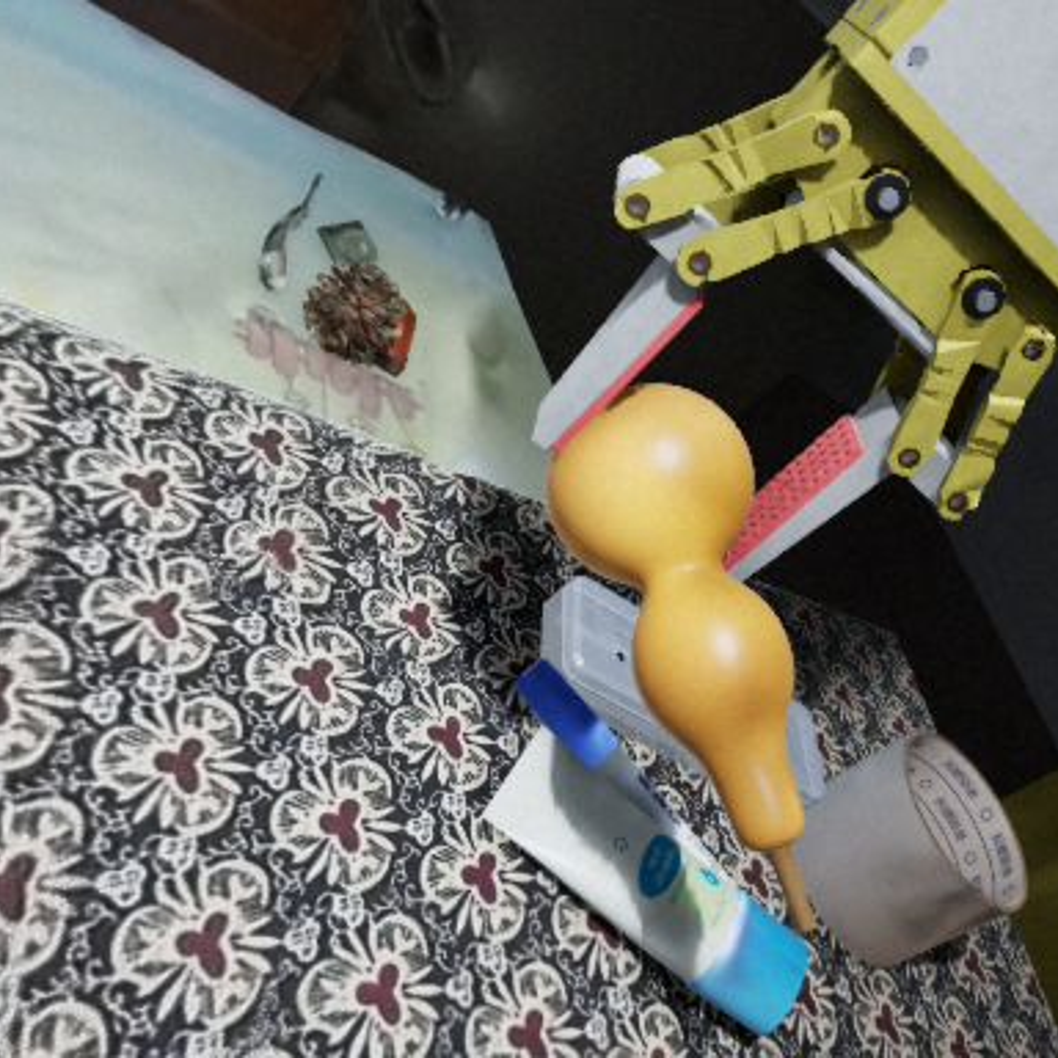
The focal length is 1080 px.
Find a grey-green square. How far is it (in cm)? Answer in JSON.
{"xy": [351, 241], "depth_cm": 72.0}
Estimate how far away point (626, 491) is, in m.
0.274
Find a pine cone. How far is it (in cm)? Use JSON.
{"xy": [354, 329], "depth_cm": 62.6}
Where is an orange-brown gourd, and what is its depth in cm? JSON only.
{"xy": [676, 497], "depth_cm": 27.4}
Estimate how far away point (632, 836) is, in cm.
36.2
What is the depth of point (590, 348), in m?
0.286
